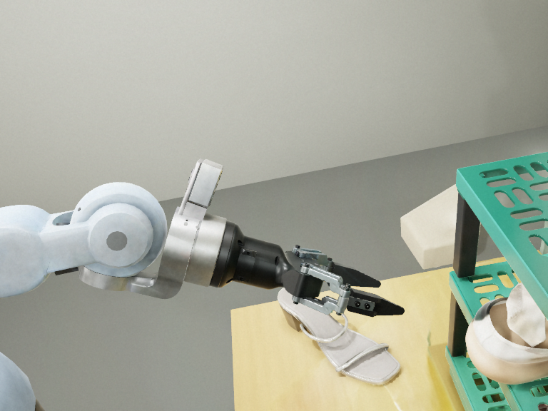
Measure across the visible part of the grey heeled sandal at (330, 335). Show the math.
Actual size ≈ 25.6 cm
Edges: (277, 298), (391, 378)
Apparent size = √((391 − 277)² + (378 − 298)²) = 139 px
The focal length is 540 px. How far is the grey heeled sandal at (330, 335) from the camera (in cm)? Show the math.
Distance = focal length × actual size ÷ apparent size = 540 × 25.6 ÷ 139 = 99.5 cm
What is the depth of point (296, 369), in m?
1.006
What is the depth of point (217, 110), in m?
1.994
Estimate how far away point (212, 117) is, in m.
2.008
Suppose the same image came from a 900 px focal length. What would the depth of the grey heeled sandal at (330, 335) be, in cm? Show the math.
Distance = focal length × actual size ÷ apparent size = 900 × 25.6 ÷ 139 = 165.8 cm
